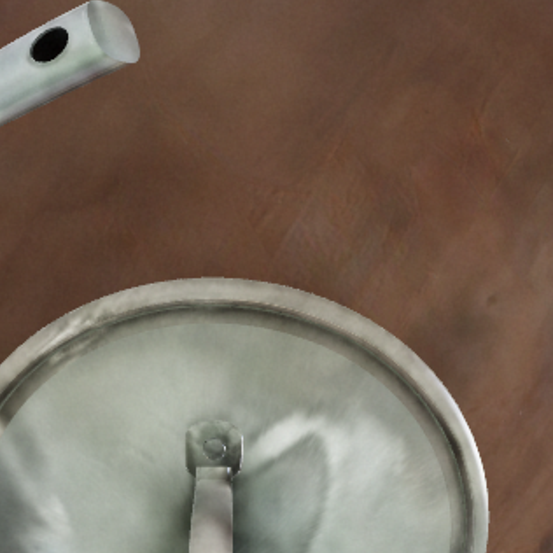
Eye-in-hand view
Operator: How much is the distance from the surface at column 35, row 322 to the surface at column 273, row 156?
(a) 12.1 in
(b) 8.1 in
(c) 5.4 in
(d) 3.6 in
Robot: (c) 5.4 in
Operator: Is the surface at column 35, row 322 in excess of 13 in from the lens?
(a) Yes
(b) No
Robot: (b) No
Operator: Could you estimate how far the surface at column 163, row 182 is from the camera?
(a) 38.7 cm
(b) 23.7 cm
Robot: (b) 23.7 cm
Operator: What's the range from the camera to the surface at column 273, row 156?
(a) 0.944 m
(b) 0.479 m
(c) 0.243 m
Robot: (c) 0.243 m
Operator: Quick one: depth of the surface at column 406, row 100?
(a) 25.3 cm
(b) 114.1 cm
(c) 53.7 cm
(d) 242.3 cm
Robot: (a) 25.3 cm
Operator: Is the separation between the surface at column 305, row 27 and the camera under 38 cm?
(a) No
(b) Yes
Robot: (b) Yes
